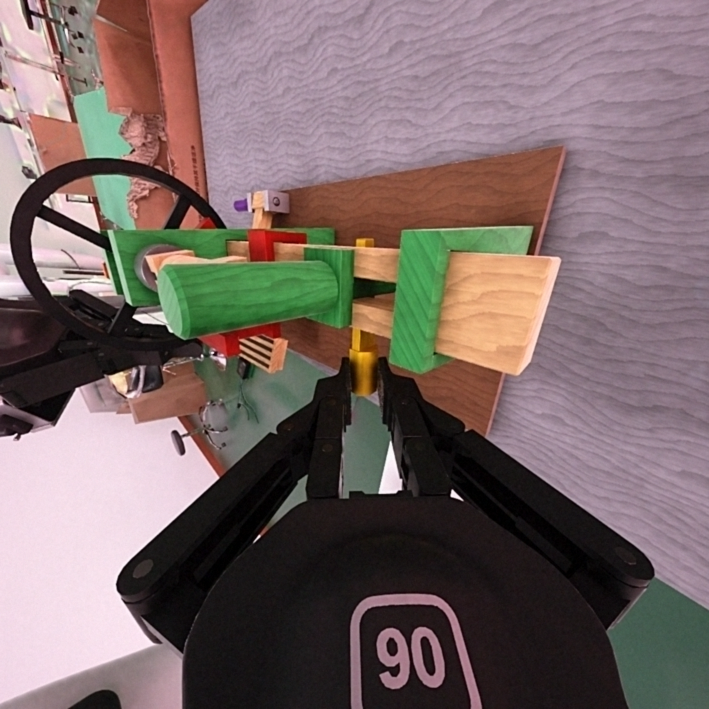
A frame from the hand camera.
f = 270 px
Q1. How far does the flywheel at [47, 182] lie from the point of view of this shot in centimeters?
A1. 13.7 cm

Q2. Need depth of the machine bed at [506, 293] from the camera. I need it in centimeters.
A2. 7.8 cm

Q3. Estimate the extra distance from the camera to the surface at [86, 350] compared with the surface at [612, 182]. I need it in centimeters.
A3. 8.4 cm

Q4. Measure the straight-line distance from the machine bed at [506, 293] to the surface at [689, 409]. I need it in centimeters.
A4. 14.1 cm

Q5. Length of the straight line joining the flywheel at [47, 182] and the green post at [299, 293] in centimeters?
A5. 15.4 cm

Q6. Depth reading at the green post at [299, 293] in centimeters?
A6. 9.9 cm

